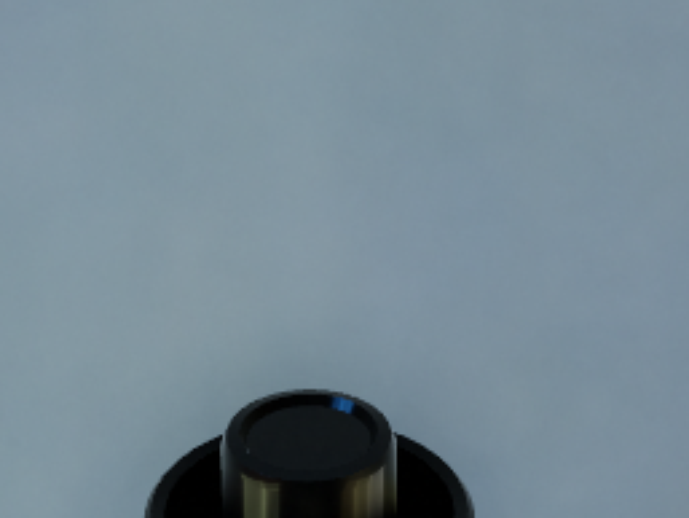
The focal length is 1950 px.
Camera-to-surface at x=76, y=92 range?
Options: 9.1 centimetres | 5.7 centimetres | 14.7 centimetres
14.7 centimetres
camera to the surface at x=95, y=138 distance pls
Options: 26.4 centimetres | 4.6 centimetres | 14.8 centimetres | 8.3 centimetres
14.8 centimetres
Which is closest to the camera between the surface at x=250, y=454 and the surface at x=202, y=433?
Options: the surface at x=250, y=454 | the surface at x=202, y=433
the surface at x=250, y=454
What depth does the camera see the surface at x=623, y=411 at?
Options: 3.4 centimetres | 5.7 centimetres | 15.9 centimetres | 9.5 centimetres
15.9 centimetres
